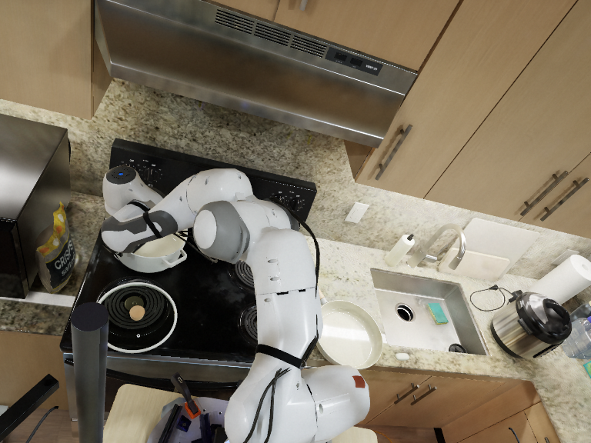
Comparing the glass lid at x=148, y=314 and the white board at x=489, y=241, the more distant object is the white board.
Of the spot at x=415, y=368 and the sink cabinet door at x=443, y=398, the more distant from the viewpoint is the sink cabinet door at x=443, y=398.
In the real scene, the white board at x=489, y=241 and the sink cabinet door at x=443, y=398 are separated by 2.6 feet, point to point.
